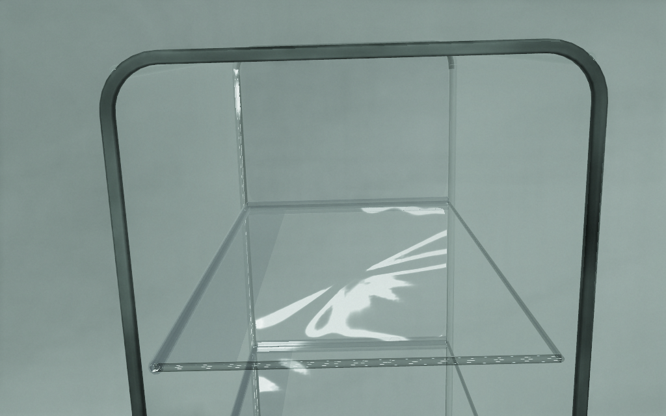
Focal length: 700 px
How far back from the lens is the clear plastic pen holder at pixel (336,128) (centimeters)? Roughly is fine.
About 18 centimetres.
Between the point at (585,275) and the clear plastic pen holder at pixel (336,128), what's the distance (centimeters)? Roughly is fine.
About 11 centimetres.
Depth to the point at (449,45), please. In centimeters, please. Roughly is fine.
About 8 centimetres.
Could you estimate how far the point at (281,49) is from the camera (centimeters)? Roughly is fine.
About 8 centimetres.
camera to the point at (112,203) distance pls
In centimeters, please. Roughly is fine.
About 9 centimetres.
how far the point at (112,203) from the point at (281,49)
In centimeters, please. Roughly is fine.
About 3 centimetres.
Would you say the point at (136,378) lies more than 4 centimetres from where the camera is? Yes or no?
Yes.
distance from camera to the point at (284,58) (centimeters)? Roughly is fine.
About 8 centimetres.
